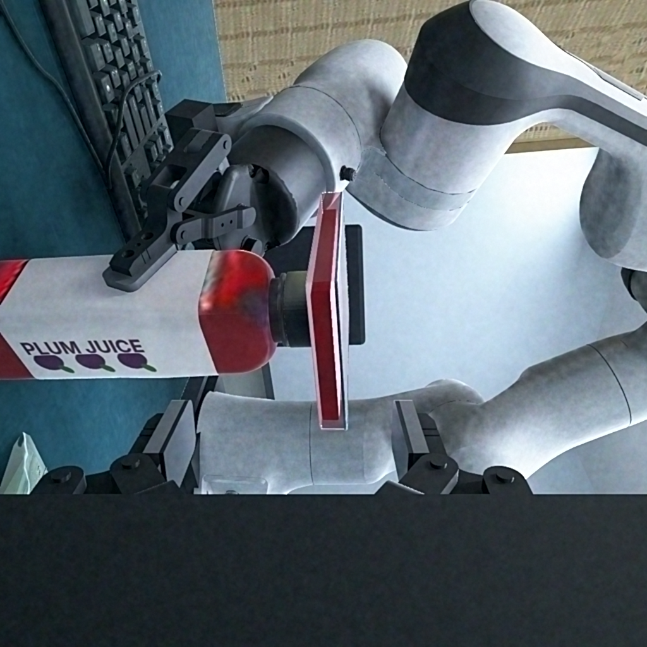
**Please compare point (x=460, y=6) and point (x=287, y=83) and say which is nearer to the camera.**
Point (x=460, y=6)

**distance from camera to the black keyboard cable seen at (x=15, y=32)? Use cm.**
33.8 cm

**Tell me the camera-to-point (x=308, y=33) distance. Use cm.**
102.4 cm

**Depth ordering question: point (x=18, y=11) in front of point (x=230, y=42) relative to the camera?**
Yes

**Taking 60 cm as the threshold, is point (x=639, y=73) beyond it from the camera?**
Yes

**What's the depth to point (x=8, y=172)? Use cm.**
33.3 cm

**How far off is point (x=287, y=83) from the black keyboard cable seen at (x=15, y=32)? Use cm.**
84.6 cm

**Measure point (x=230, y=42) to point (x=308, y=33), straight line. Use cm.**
15.3 cm

